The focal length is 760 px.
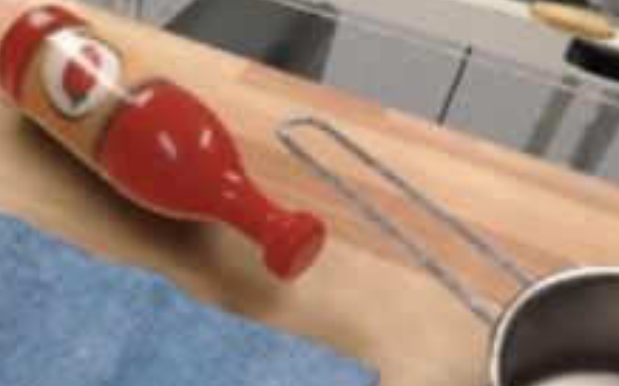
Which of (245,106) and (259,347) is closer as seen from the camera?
(259,347)

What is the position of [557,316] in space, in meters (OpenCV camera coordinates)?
(0.054, 0.027, 0.188)

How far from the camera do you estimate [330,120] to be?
0.267m

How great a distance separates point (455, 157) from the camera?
26.7 centimetres

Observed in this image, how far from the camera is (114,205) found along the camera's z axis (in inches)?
8.17

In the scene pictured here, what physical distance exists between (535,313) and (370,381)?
3.8cm

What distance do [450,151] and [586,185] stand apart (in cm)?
4.3

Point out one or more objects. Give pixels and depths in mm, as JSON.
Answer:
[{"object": "red sauce bottle", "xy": [132, 97], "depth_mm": 193}]

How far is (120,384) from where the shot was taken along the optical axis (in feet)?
0.513

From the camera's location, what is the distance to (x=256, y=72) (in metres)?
0.281

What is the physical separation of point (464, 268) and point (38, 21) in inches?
5.47

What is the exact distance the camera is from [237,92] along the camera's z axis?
0.878ft

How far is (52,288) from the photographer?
0.170 m

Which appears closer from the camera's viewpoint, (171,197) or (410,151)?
(171,197)

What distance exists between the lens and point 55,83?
0.658 ft

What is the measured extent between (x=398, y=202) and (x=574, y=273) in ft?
0.213

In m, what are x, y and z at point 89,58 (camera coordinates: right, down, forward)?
(-0.060, -0.037, 0.202)
